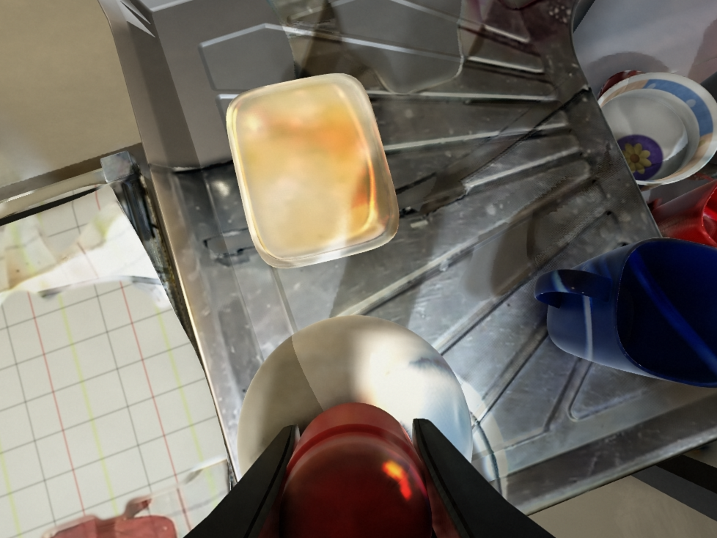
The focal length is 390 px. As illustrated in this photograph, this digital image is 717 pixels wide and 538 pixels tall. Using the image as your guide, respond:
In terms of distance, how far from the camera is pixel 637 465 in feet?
0.982

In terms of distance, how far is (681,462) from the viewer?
1.722ft

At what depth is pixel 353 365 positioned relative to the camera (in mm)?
100

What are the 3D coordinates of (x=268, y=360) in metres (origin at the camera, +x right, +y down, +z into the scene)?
(-0.026, 0.027, 0.114)

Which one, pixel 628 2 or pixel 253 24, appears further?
pixel 628 2

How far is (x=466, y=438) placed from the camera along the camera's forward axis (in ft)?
0.345

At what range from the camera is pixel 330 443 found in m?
0.067

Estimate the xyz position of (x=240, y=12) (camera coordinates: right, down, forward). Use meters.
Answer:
(-0.108, -0.234, 0.356)

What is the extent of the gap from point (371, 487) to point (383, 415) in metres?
0.022

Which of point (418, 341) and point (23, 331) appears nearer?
point (418, 341)

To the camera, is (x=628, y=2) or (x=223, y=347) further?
(x=628, y=2)

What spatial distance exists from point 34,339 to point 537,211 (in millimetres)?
530

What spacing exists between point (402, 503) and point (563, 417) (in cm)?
30.4

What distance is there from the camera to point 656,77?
0.401 meters

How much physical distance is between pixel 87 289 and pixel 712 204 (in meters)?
0.713

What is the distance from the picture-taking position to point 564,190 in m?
0.338

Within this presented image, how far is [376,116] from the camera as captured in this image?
346 mm
